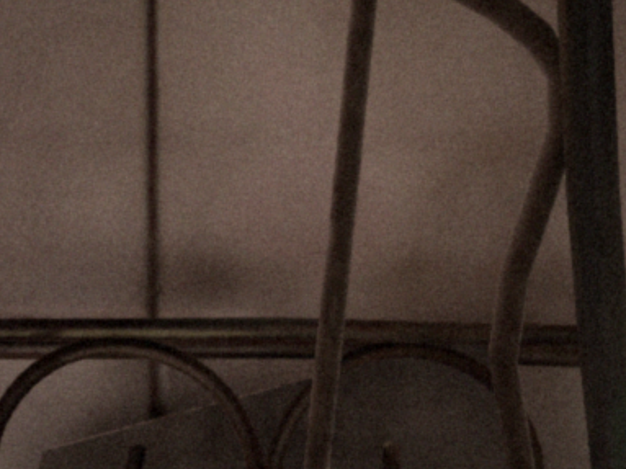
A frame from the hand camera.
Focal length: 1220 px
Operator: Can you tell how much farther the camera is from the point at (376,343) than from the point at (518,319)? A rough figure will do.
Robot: 6 cm.
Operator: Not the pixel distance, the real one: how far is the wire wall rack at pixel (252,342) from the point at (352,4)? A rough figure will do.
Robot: 12 cm.
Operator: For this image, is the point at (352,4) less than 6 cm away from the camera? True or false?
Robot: False.
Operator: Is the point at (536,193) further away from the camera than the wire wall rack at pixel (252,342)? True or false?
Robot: False.
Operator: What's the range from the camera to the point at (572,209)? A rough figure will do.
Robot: 8 cm.
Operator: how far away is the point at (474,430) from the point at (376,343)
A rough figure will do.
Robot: 5 cm.
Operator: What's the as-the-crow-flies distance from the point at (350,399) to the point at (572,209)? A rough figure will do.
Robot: 13 cm.
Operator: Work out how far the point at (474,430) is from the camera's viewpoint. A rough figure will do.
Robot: 21 cm.
